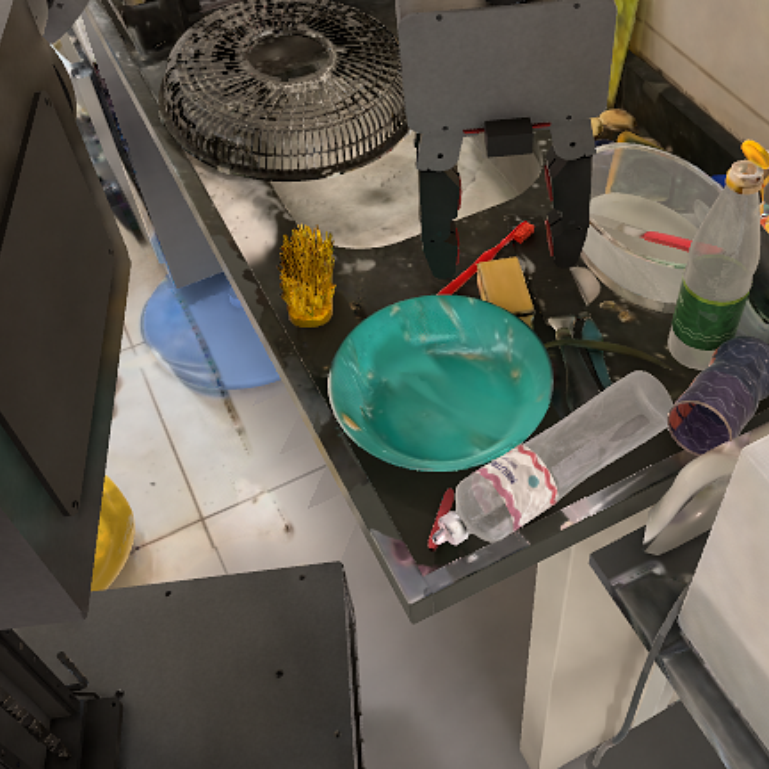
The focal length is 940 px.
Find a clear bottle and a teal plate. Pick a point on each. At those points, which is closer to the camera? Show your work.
Clear bottle: pixel (524, 472), depth ≈ 82.5 cm
Teal plate: pixel (453, 404), depth ≈ 94.5 cm
Comparison: 82.5 < 94.5
Answer: clear bottle
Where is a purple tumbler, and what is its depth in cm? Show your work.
Pixel: (707, 422)
Edges: (683, 448), (765, 343)
Apparent size = √((765 - 683)² + (448 - 343)²) = 133 px
Physical size ≈ 13.0 cm
Depth = focal length × physical size / apparent size = 940 × 13.0 / 133 = 91.9 cm
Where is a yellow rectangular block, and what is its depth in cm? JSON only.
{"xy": [502, 285], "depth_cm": 100.8}
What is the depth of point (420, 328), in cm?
99.2
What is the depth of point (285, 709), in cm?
127.1
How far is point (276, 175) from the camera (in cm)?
117.6
